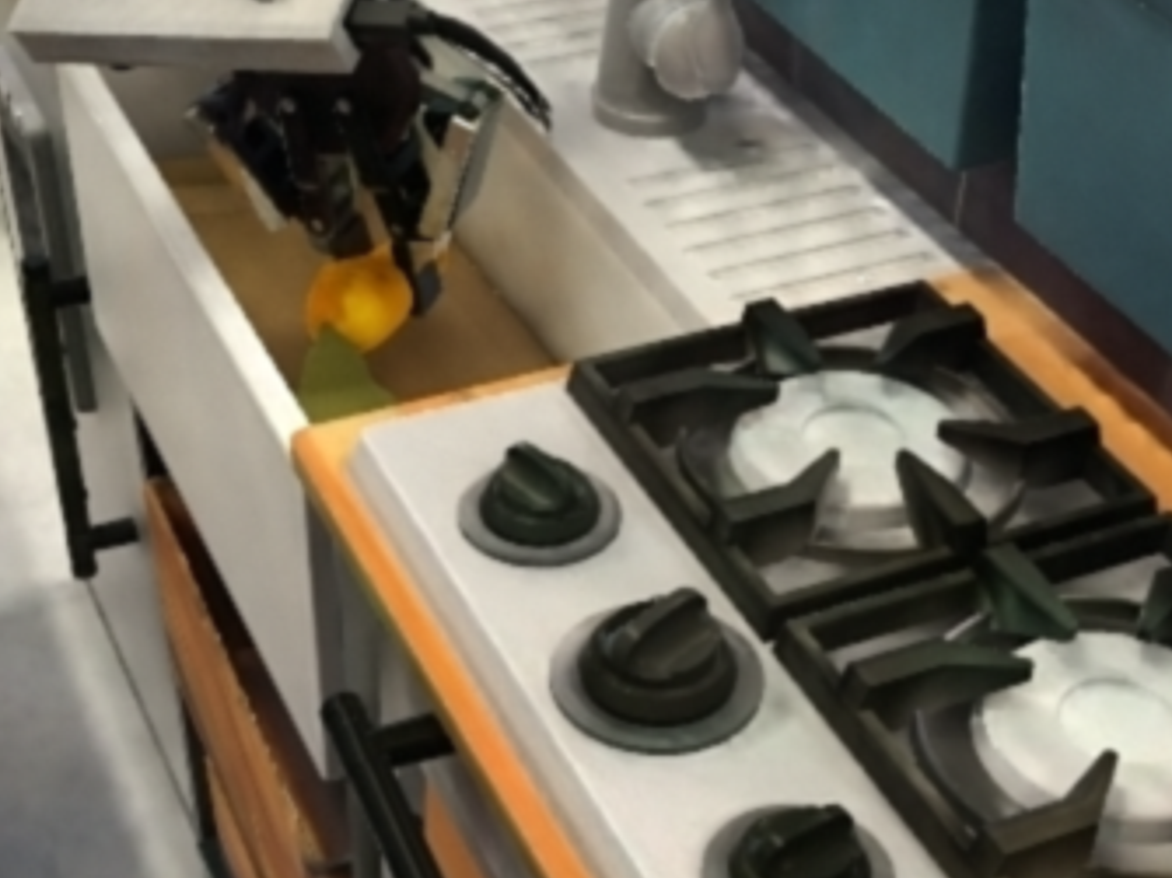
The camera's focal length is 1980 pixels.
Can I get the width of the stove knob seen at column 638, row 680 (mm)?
I'd put it at 41 mm.
